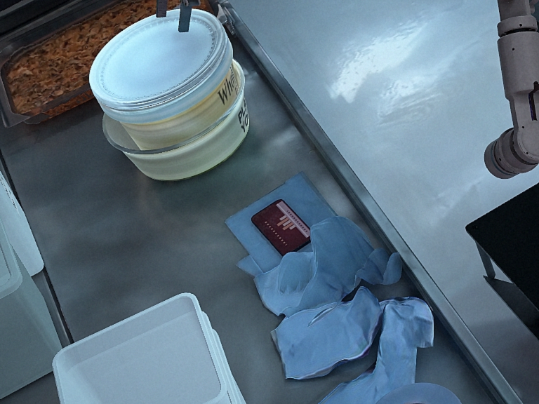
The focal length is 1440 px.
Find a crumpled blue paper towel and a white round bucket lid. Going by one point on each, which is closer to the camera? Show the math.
Crumpled blue paper towel: pixel (324, 352), depth ≈ 240.3 cm
White round bucket lid: pixel (121, 74), depth ≈ 282.7 cm
Comparison: 240.3 < 282.7
Closer: crumpled blue paper towel
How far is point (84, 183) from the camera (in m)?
2.977
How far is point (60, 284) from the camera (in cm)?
277.3
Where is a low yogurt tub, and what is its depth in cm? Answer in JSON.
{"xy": [172, 167], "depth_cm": 283.6}
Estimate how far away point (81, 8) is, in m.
3.366
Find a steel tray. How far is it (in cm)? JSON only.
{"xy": [31, 22], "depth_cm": 339.5}
